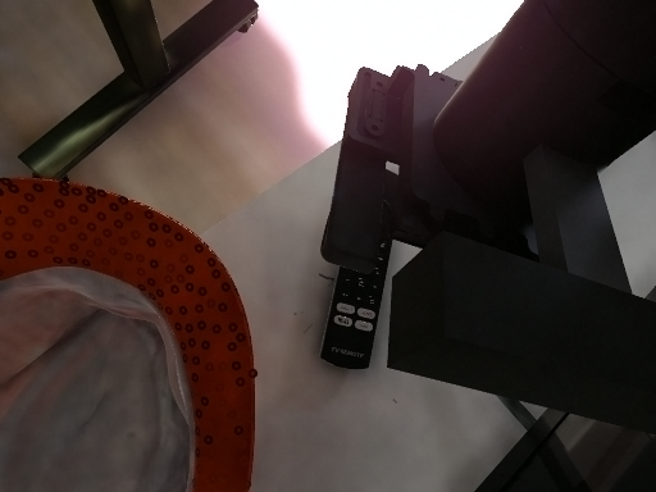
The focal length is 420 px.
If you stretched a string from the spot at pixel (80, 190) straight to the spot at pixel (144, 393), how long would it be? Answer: About 151mm
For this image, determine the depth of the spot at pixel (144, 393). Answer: About 276mm
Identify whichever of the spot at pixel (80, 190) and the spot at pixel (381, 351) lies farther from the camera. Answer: The spot at pixel (381, 351)
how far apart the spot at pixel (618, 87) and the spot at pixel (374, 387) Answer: About 257mm
